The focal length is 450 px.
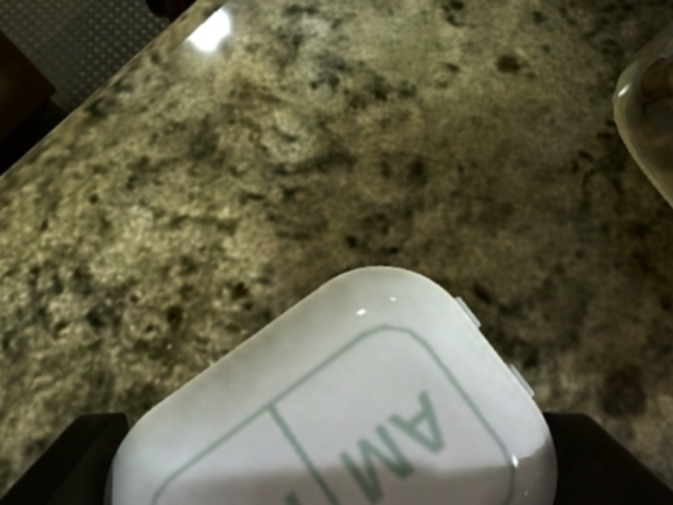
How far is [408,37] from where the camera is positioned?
0.127 m

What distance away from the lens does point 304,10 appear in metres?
0.128

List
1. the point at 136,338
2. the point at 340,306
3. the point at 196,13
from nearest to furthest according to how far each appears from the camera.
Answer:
1. the point at 340,306
2. the point at 136,338
3. the point at 196,13

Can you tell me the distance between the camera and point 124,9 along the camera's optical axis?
4.074 feet

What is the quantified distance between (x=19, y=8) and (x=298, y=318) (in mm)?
1633

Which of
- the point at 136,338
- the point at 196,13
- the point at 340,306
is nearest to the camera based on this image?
the point at 340,306

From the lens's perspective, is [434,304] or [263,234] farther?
[263,234]

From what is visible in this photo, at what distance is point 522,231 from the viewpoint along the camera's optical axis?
116 millimetres

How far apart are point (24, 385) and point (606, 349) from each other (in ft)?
0.453

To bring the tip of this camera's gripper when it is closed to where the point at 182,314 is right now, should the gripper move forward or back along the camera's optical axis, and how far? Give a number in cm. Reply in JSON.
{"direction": "forward", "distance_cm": 3.3}

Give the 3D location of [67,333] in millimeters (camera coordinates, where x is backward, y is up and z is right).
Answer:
(-105, -20, -65)

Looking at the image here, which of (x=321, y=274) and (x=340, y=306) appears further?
(x=321, y=274)

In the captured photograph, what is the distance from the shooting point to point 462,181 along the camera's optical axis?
118 millimetres

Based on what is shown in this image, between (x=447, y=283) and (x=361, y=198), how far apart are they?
30mm

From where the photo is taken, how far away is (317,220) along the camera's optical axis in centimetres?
11.4

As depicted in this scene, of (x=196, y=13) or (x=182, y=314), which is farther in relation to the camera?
(x=196, y=13)

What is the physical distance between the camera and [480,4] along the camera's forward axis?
13.1 centimetres

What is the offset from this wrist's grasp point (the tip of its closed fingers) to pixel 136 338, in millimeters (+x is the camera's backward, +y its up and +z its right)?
(-31, 12, -47)

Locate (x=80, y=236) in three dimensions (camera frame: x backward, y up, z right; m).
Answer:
(-0.111, 0.004, -0.065)

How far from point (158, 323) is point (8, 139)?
1.360 metres

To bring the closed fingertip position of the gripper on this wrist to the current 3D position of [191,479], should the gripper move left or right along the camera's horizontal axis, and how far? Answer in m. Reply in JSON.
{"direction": "left", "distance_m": 0.017}

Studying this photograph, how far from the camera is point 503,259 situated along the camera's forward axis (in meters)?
0.114

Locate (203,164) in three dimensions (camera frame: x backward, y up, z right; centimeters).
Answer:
(-11.6, 2.3, -3.5)

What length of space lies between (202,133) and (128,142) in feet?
0.066

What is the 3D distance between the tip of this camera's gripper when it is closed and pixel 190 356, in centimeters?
4.6

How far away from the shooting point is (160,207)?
0.113 m

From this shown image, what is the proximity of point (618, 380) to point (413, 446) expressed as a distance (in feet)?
0.251
